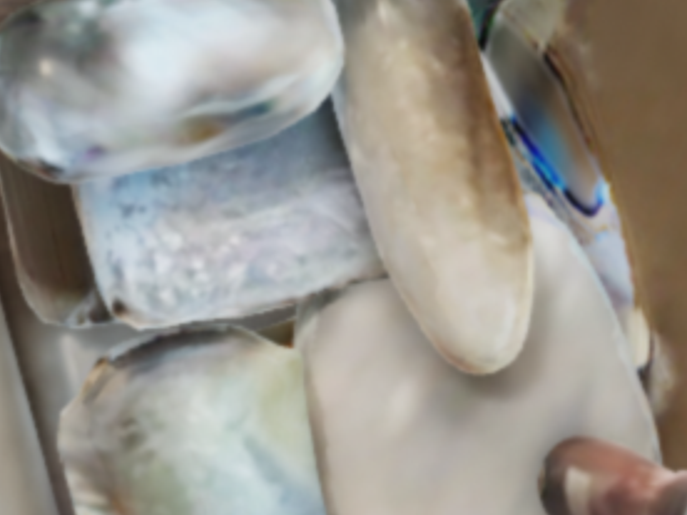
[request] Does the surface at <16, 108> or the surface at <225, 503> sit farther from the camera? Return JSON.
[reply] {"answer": "surface at <225, 503>"}
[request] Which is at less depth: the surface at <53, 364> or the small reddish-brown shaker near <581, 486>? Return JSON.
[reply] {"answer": "small reddish-brown shaker near <581, 486>"}
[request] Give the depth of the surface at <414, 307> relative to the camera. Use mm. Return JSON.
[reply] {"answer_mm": 405}
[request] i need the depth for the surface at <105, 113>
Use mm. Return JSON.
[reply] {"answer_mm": 341}
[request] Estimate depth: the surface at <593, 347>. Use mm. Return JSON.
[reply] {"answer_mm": 461}
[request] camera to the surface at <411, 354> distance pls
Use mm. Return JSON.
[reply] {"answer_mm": 439}
